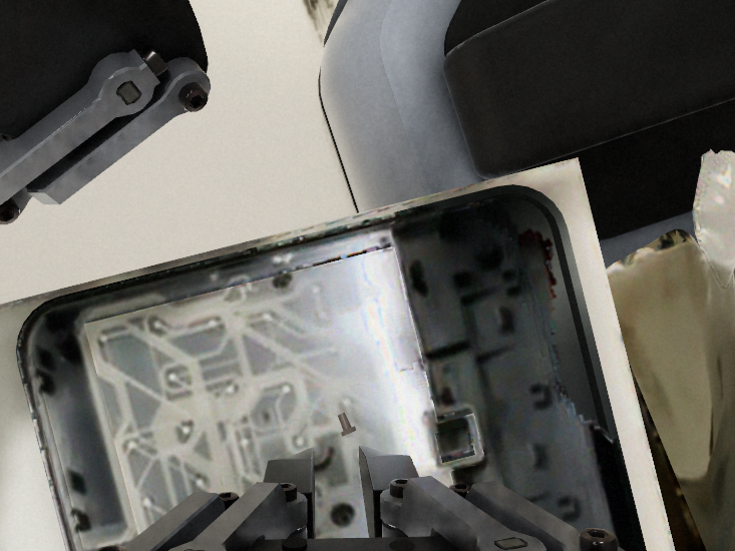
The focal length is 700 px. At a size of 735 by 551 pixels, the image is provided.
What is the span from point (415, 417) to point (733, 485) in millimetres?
188

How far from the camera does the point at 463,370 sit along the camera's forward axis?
25.6 cm

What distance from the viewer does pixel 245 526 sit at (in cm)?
12.9

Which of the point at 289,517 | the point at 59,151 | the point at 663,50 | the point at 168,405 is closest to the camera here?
the point at 59,151

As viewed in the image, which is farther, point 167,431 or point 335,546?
point 167,431

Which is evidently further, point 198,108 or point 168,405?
point 168,405

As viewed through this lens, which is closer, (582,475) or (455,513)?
(455,513)

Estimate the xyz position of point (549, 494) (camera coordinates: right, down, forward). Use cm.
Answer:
(6.5, 7.9, 26.1)

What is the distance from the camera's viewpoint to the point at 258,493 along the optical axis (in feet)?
0.469

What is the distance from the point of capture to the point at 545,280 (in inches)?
10.12

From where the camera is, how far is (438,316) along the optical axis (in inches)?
10.03

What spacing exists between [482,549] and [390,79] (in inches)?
24.68

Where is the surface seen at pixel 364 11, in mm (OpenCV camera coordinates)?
(-3, -272, 716)

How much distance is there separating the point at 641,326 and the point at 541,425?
11.0 cm

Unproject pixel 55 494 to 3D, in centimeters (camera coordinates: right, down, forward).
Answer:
(-11.0, 7.7, 24.2)

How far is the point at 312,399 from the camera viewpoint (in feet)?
0.815

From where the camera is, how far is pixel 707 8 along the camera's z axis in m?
0.533

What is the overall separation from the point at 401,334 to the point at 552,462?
0.236 ft

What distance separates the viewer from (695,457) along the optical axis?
0.330m

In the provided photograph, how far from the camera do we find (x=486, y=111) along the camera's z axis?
2.088ft

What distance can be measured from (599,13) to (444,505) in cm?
53.0

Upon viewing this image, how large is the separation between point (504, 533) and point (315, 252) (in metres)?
0.143

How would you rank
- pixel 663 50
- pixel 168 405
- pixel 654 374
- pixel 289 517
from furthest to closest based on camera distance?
1. pixel 663 50
2. pixel 654 374
3. pixel 168 405
4. pixel 289 517
